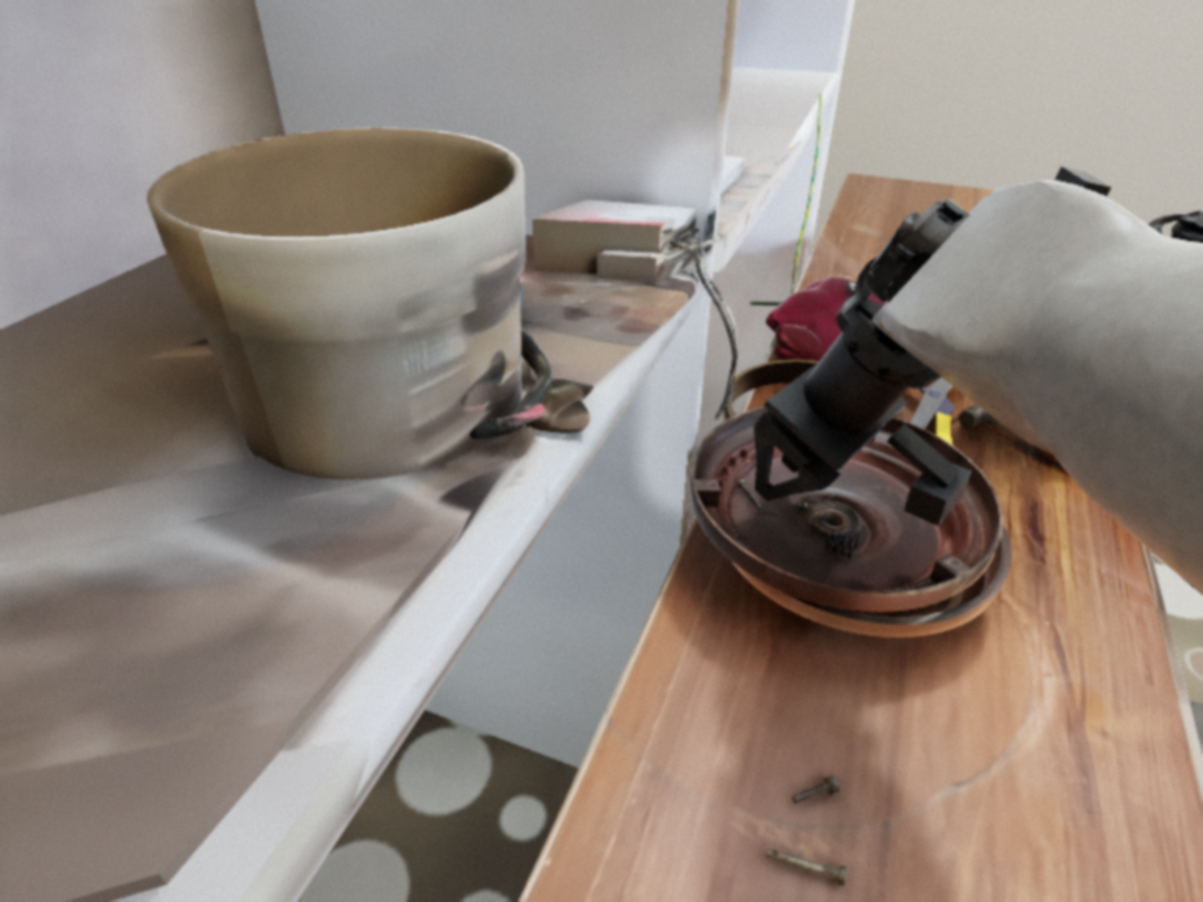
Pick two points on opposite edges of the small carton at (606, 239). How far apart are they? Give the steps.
Real size ≈ 9.5 cm
Opposite edges: (532, 234), (670, 245)
Apparent size = sqrt((670 - 532)^2 + (245 - 234)^2) = 138 px
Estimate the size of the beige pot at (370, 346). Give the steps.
Real size ≈ 13.7 cm
Opposite edges: (188, 307), (519, 299)
Apparent size = sqrt((519 - 188)^2 + (307 - 299)^2) = 331 px
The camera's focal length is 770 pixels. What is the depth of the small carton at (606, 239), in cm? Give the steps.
Depth = focal length * real size / apparent size = 770 * 9.5 / 138 = 53.0 cm
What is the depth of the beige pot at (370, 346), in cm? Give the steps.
Depth = focal length * real size / apparent size = 770 * 13.7 / 331 = 31.9 cm
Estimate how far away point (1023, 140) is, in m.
2.010
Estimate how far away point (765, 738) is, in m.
0.512
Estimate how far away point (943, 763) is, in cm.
49.9
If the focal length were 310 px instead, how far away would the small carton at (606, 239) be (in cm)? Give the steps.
Depth = focal length * real size / apparent size = 310 * 9.5 / 138 = 21.3 cm
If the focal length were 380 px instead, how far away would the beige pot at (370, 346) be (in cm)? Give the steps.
Depth = focal length * real size / apparent size = 380 * 13.7 / 331 = 15.7 cm
